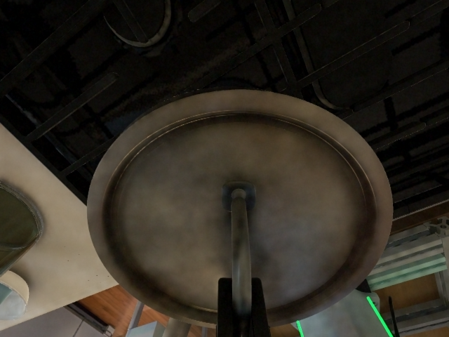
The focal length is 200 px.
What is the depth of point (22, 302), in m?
0.401
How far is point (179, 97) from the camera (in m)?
0.113
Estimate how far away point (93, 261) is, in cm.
36.4
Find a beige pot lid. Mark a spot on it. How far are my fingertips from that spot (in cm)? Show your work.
Where the fingertips would meet: at (239, 288), depth ≈ 10.5 cm
Beige pot lid: at (228, 178), depth ≈ 10.9 cm
Forward = object depth − fingertip depth = 10.9 − 10.5 = 0.4 cm
Right of the fingertips ≈ -0.6 cm
Down from the fingertips ≈ -5.8 cm
Distance = √(forward² + right² + down²) = √(0.4² + (-0.6)² + (-5.8)²) = 5.8 cm
